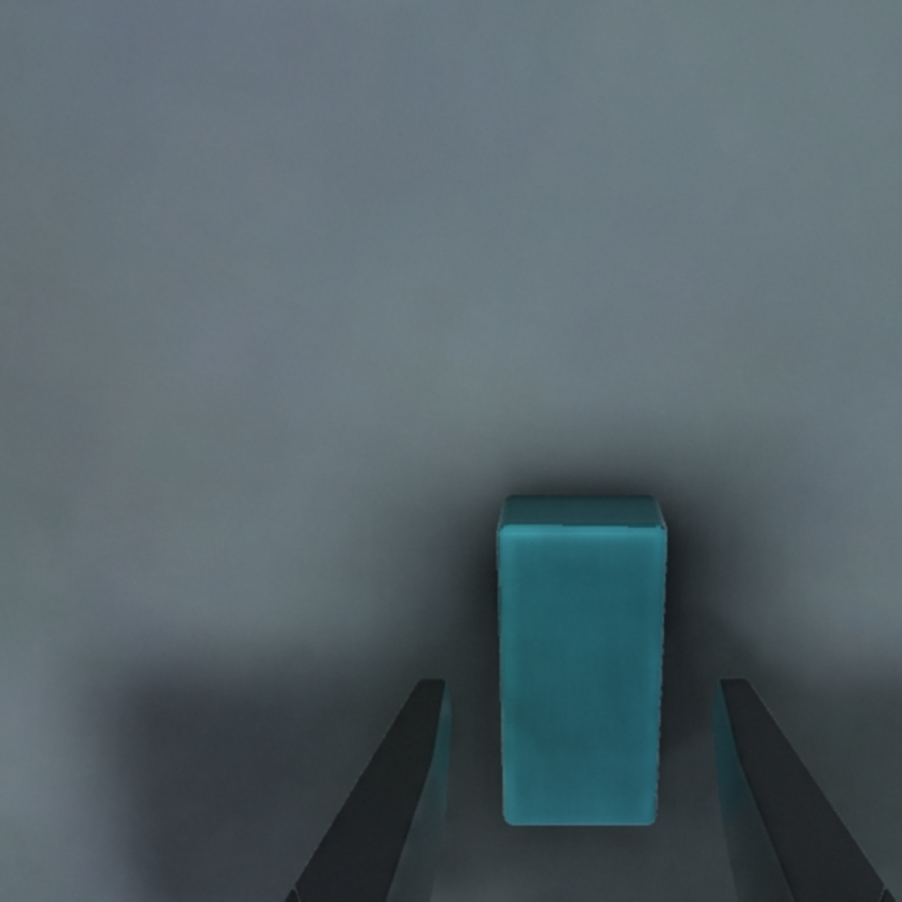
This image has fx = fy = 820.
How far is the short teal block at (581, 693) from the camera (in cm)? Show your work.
True size ≈ 5.7 cm
Endpoints: (581, 494), (581, 825)
Size in pixels = 825 - 494 = 331 px
Depth = focal length * true size / size in pixels = 820 * 5.7 / 331 = 14.1 cm
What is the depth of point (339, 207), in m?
0.128
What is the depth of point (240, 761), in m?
0.156
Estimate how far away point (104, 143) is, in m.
0.125
